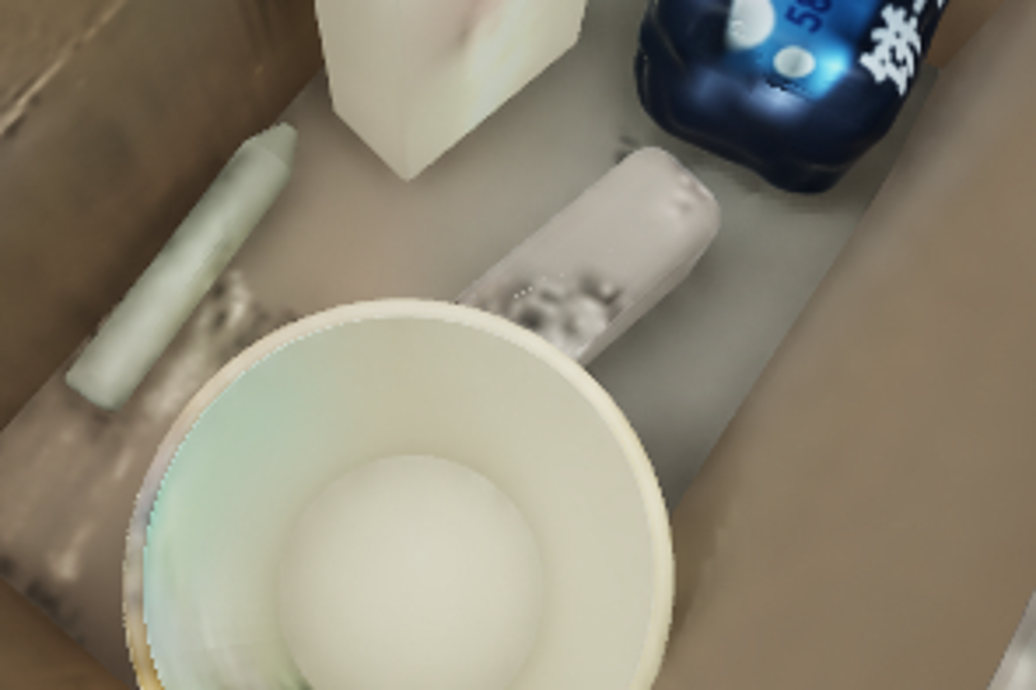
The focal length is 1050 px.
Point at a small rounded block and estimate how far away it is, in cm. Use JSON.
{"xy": [617, 257], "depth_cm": 19.9}
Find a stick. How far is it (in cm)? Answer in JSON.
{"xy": [232, 215], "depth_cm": 22.2}
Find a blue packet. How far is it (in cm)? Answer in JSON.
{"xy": [803, 43], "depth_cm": 20.0}
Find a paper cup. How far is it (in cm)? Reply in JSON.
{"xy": [446, 576], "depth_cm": 20.7}
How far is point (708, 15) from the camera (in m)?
0.203
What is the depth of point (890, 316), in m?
0.138
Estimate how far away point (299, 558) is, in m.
0.207
